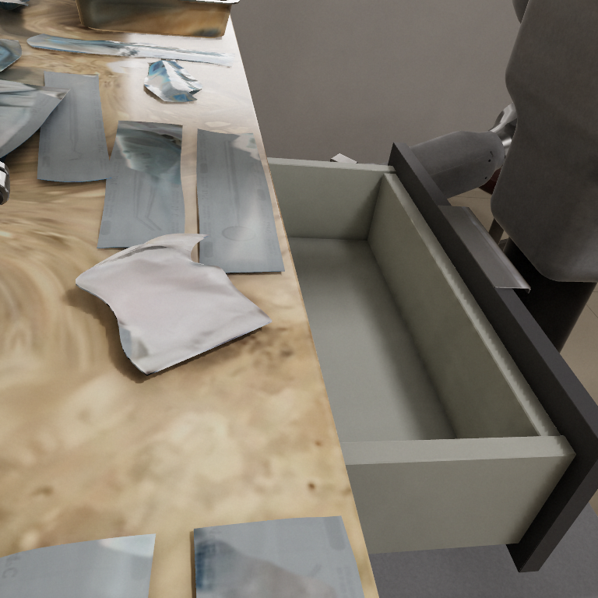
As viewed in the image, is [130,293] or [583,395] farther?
[583,395]

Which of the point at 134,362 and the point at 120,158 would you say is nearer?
the point at 134,362

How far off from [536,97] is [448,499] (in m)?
0.502

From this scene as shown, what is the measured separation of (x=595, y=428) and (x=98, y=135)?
1.447ft

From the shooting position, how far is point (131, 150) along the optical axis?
1.577 feet

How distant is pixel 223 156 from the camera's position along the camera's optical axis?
49.6 centimetres

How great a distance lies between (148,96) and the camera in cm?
59.5

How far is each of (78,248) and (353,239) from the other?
19.00 inches

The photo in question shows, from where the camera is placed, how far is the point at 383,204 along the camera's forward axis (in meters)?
0.740

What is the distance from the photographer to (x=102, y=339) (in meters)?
0.304

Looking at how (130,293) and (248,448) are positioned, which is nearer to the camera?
(248,448)

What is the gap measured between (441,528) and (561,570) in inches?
29.21

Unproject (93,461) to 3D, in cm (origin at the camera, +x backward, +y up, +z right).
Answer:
(-24.5, -6.8, -8.6)

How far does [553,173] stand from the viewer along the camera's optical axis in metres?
0.688

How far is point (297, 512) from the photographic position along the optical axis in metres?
0.239

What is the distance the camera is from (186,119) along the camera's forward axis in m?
0.561

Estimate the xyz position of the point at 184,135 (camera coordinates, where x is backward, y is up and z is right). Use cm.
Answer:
(-52.9, 14.7, -10.3)
